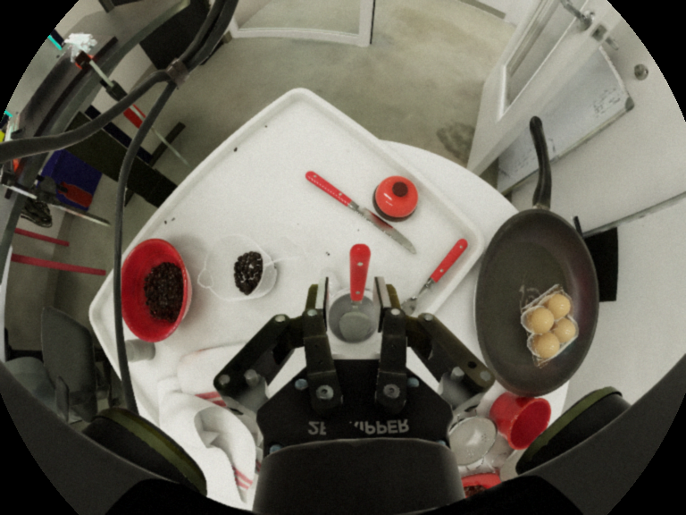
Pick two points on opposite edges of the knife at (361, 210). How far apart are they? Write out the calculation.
Physical size ~ 20.5 cm
Edges: (306, 172), (415, 248)
Size in the image = sqrt((415 - 306)**2 + (248 - 172)**2) = 133 px
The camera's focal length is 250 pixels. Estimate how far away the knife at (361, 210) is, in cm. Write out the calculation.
Depth = focal length * physical size / size in the image = 250 * 20.5 / 133 = 38.5 cm
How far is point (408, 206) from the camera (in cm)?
35.2
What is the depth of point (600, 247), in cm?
44.6
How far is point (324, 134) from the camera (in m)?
0.409
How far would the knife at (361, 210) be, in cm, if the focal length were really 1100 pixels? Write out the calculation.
Depth = focal length * physical size / size in the image = 1100 * 20.5 / 133 = 169.5 cm
